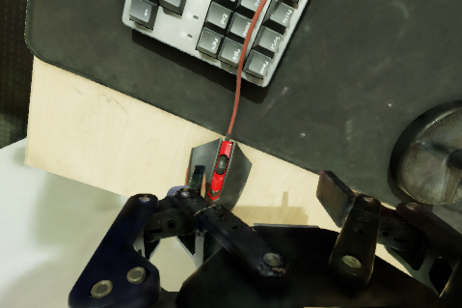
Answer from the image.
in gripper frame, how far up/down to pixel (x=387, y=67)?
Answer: up by 7.4 centimetres
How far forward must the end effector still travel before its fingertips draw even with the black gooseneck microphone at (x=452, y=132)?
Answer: 6.4 centimetres
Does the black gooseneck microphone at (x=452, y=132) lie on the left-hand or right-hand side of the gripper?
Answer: right
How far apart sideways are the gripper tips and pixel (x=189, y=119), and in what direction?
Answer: left by 6.3 centimetres
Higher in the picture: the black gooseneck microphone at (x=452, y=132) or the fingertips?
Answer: the black gooseneck microphone at (x=452, y=132)
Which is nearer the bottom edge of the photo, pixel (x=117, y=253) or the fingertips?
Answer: pixel (x=117, y=253)
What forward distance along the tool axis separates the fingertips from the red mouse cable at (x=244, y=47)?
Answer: 3.4 centimetres
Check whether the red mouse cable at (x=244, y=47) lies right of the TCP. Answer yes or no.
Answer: no
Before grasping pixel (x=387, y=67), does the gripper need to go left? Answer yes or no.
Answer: no
